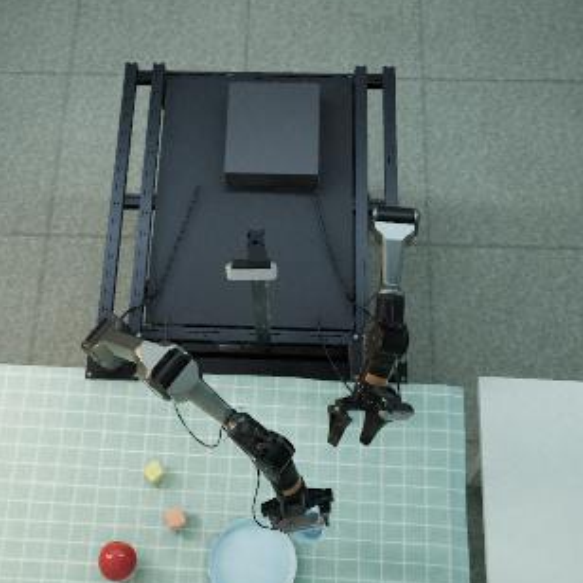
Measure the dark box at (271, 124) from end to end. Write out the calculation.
Physical size: about 27.1 cm
Endpoints: (271, 81), (271, 185)
Apparent size = 185 - 81 = 104 px
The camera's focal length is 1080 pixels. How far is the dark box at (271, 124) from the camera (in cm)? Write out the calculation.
Depth = focal length * physical size / apparent size = 1080 * 27.1 / 104 = 281.4 cm
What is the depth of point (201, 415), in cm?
240.0
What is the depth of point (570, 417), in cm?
236.6
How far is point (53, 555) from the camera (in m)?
2.279
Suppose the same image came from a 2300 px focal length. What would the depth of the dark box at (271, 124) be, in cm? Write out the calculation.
Depth = focal length * physical size / apparent size = 2300 * 27.1 / 104 = 599.3 cm
